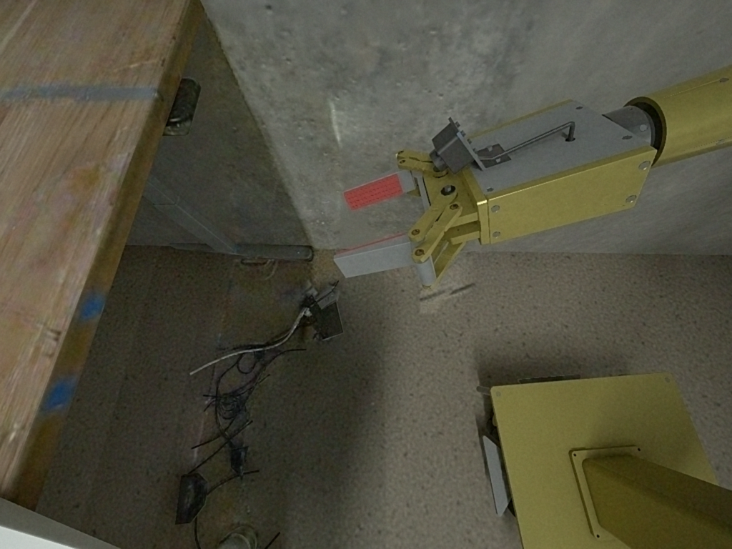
(1) the spot at pixel (629, 32) further than 69 cm from cam
Reply YES or NO.
Solution: NO
(2) Please tell me the depth of the spot at pixel (555, 312) as seen from the camera.
Solution: 106.2 cm
(3) need distance the spot at pixel (126, 163) to the spot at pixel (508, 298)
Solution: 118.7 cm
